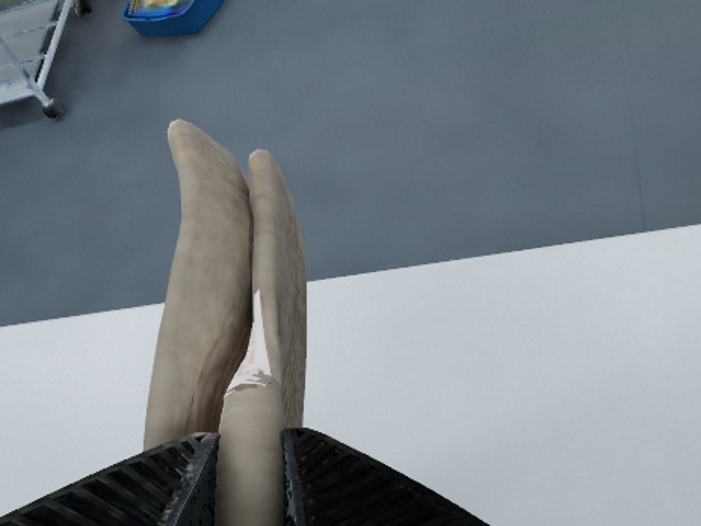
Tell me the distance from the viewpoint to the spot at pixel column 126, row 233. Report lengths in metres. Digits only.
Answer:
1.85
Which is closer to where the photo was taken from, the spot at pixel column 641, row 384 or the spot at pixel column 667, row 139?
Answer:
spot at pixel column 641, row 384
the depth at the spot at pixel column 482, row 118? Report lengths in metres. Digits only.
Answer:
1.65
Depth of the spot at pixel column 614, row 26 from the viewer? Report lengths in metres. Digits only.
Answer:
1.66
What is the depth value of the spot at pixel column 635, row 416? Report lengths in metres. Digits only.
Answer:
0.46
